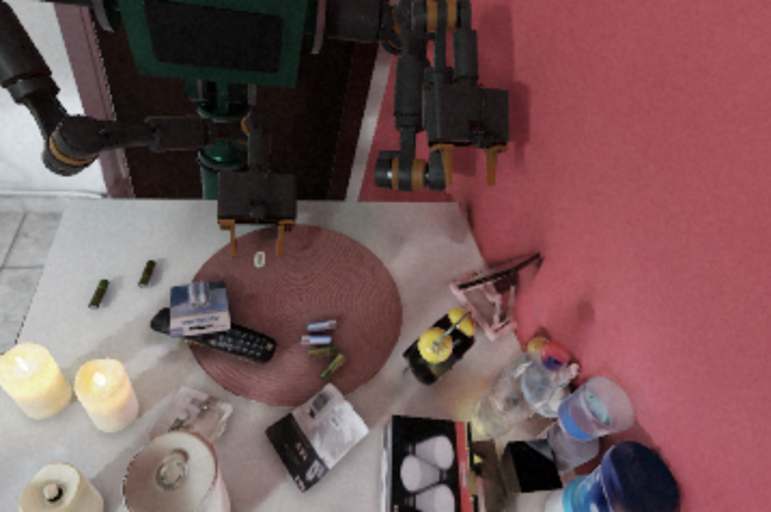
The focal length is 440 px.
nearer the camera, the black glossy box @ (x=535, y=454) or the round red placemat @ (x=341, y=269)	The black glossy box.
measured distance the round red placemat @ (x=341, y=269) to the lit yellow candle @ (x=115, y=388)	42 cm.
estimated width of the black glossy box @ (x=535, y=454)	8 cm.
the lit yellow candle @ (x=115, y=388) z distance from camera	53 cm.
